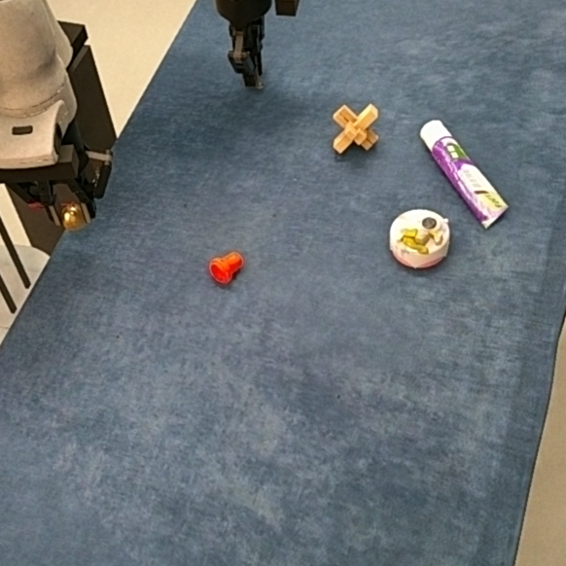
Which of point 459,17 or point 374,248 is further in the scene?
point 459,17

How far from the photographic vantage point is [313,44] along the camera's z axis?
1.500 meters

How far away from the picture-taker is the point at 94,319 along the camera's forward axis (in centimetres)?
122.9

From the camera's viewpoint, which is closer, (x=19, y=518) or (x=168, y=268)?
(x=19, y=518)

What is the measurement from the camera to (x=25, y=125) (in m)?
1.057

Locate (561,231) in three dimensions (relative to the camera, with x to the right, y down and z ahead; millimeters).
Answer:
(341, -62, 1252)

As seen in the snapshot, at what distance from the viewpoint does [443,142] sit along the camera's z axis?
1314 millimetres

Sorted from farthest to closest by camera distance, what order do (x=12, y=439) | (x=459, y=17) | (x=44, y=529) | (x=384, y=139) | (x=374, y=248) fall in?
(x=459, y=17) → (x=384, y=139) → (x=374, y=248) → (x=12, y=439) → (x=44, y=529)

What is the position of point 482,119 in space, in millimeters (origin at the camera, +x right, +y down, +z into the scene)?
(269, -221, 1380)

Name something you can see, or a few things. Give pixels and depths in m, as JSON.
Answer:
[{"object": "wooden cross shaped puzzle", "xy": [362, 130], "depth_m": 1.328}, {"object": "tube", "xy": [456, 171], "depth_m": 1.293}, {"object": "small stopper shaped toy", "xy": [226, 269], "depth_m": 1.225}, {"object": "golden bell", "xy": [68, 216], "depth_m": 1.234}]

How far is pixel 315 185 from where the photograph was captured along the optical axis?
1332 mm

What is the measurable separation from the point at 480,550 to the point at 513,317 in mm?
289

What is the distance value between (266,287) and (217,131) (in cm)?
28.0

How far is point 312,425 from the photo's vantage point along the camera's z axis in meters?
1.118

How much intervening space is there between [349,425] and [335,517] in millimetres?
109

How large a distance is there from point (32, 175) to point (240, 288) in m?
0.291

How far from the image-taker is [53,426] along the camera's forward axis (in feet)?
3.753

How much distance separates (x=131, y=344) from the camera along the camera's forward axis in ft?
3.945
